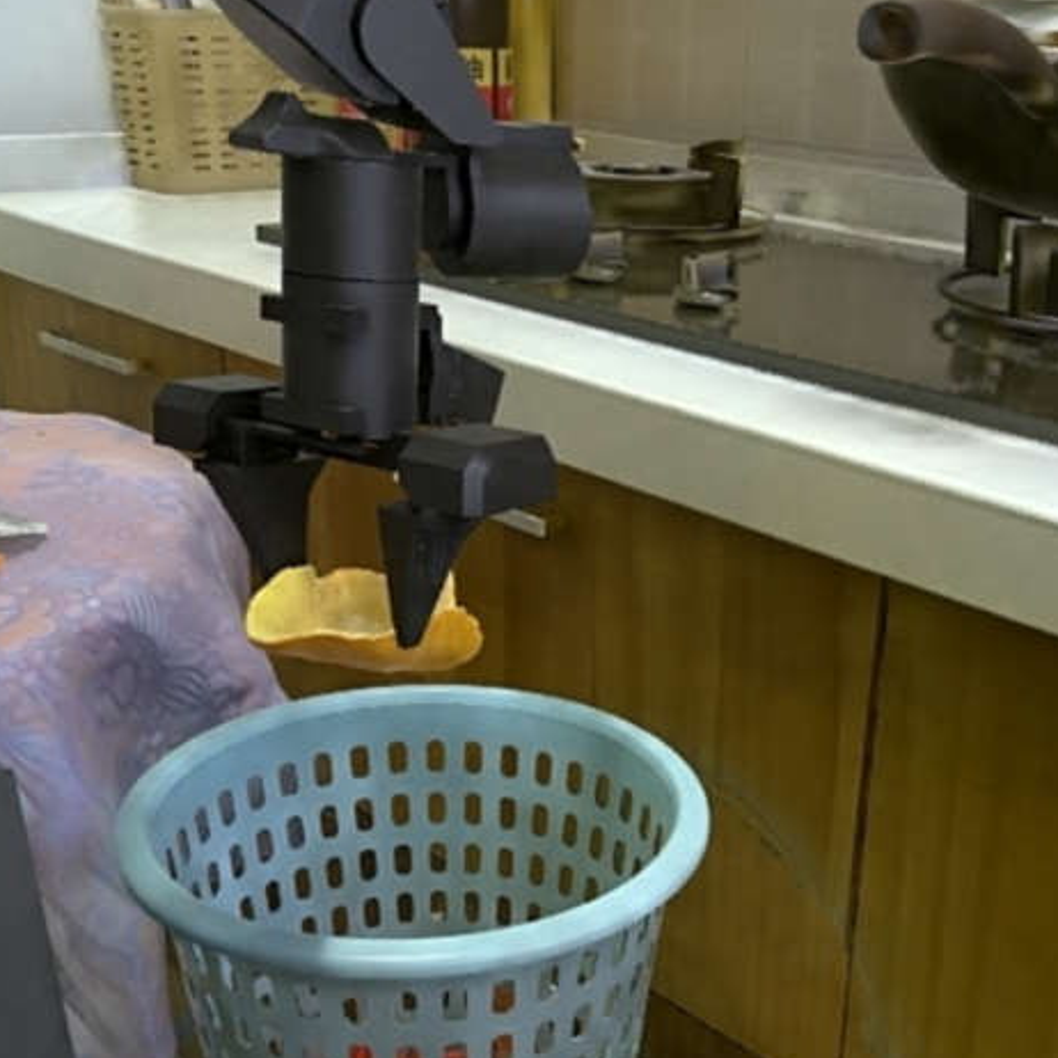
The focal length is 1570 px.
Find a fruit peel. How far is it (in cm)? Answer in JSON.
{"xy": [305, 626], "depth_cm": 73.0}
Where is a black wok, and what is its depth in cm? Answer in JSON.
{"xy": [1001, 147], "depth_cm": 87.4}
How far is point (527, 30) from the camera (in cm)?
161.1
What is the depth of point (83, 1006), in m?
0.816
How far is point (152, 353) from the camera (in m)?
1.233
